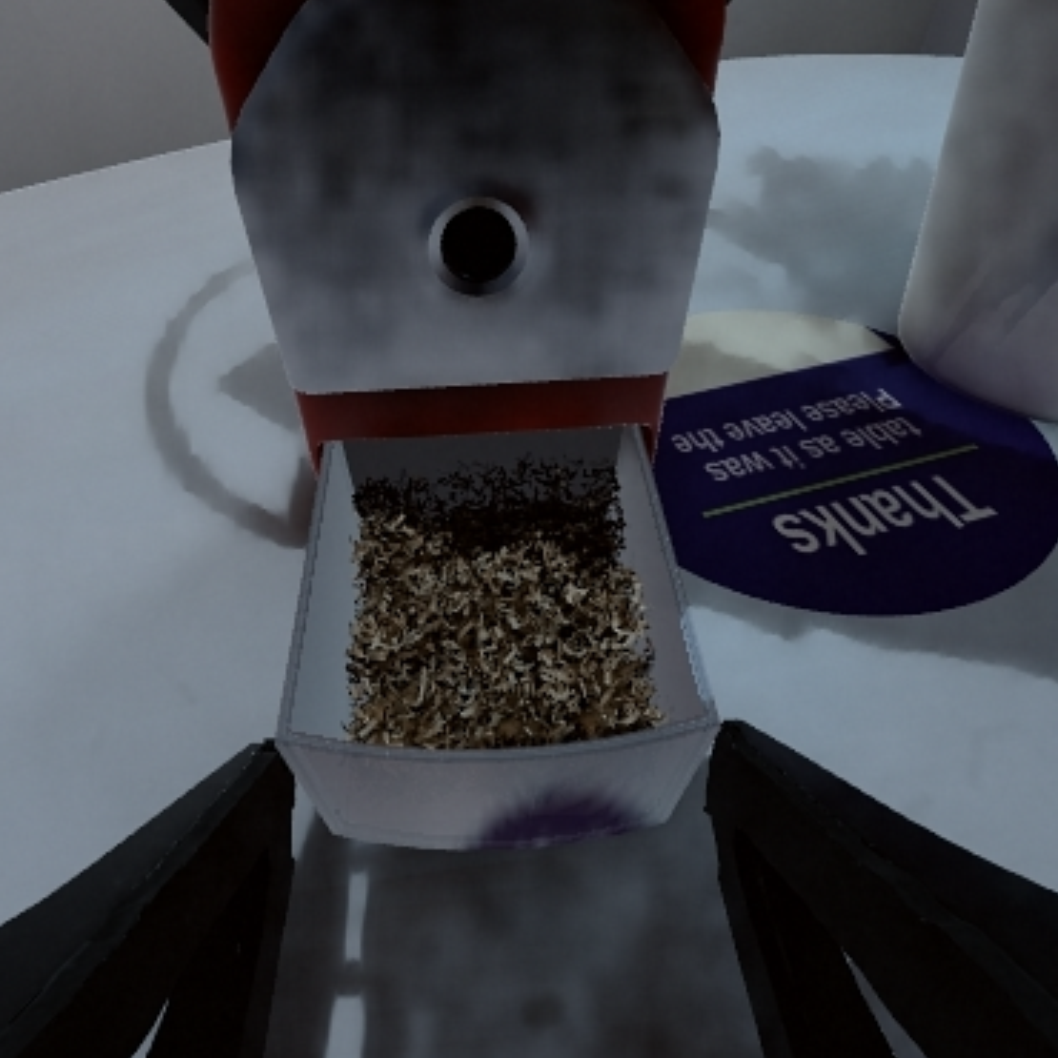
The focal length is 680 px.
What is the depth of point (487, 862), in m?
0.11
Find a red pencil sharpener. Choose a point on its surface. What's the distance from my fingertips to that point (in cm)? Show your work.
Where the fingertips would meet: pixel (497, 770), depth ≈ 9.4 cm
Red pencil sharpener: pixel (516, 250), depth ≈ 8.2 cm
Ahead = object depth − fingertip depth = 8.2 − 9.4 = -1.2 cm
Right of the fingertips ≈ 0.2 cm
Down from the fingertips ≈ -6.7 cm
Straight-line distance = √(ahead² + right² + down²) = √((-1.2)² + 0.2² + (-6.7)²) = 6.8 cm
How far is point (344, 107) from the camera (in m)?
0.07
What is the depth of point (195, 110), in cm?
41.9
